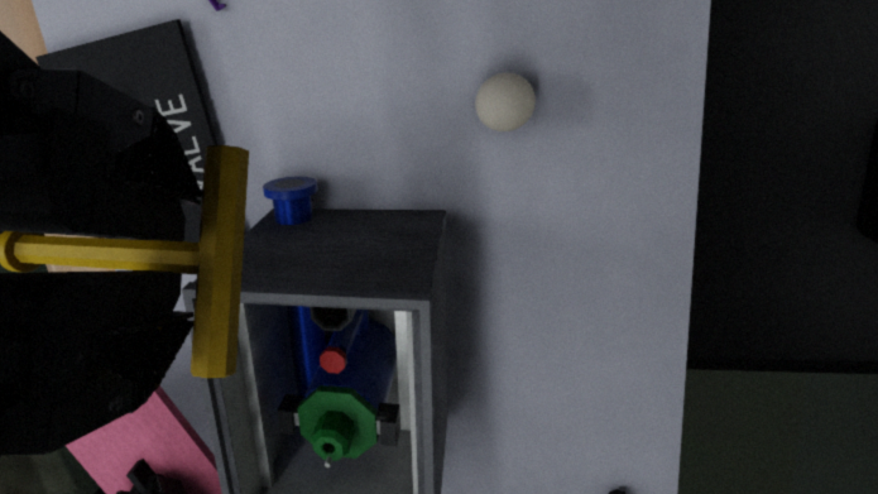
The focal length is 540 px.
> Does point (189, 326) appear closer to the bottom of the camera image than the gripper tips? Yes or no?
yes
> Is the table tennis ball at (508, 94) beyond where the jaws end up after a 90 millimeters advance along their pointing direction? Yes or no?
yes
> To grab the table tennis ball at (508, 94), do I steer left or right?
right
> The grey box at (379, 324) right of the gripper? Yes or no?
yes
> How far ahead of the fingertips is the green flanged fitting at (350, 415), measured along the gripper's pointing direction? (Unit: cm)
20.4 centimeters
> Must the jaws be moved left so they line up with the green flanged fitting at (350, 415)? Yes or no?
no
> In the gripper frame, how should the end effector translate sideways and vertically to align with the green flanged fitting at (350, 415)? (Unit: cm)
3.6 centimeters right, 11.2 centimeters down
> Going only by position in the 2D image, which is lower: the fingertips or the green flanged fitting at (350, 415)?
the green flanged fitting at (350, 415)
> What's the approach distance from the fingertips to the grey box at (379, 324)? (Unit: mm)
287 millimeters
